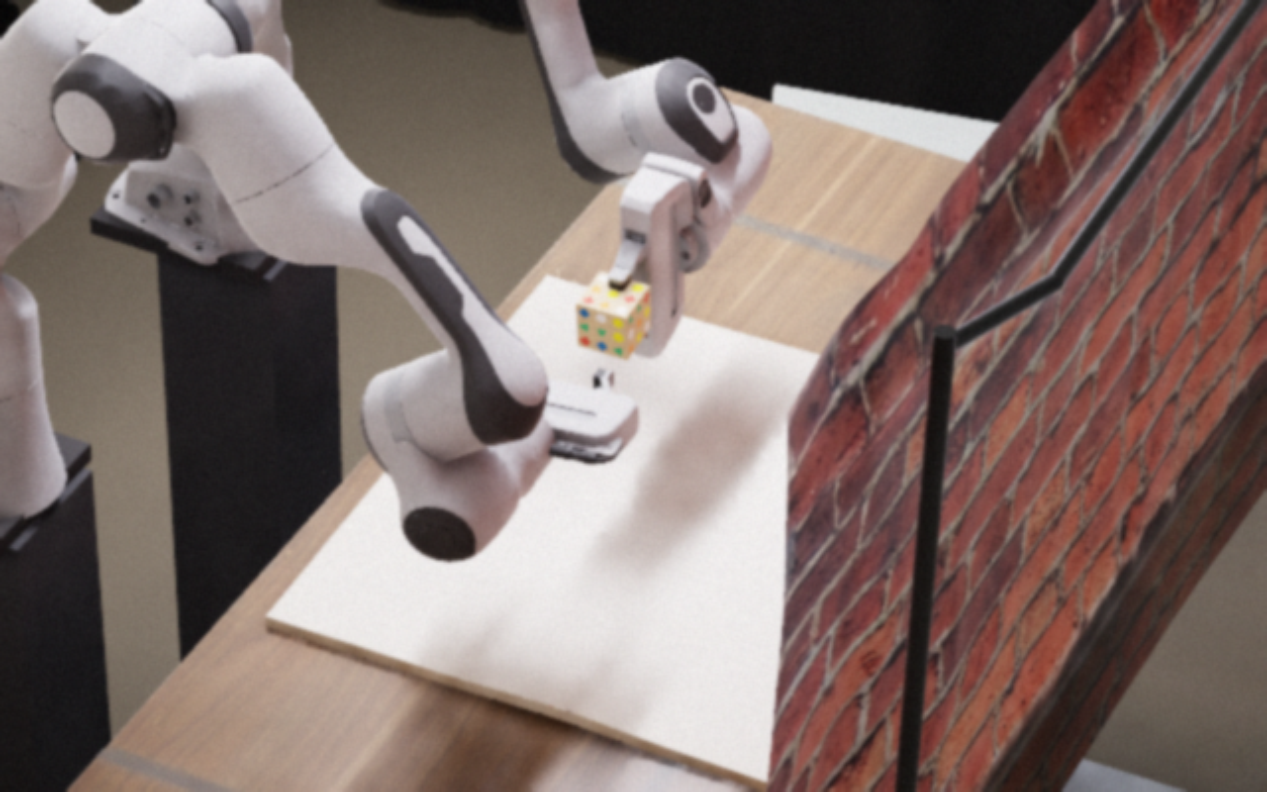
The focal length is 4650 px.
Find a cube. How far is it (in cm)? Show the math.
Position in the image: (624, 323)
Endpoints: (603, 352), (620, 291)
Size in the image = sqrt((620 - 603)^2 + (352 - 291)^2) = 63 px
Physical size: about 6.2 cm
Distance = focal length * physical size / size in the image = 4650 * 6.2 / 63 = 457.6 cm
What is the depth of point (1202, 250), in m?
4.481
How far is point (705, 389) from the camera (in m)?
4.769
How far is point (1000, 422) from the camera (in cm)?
400.7
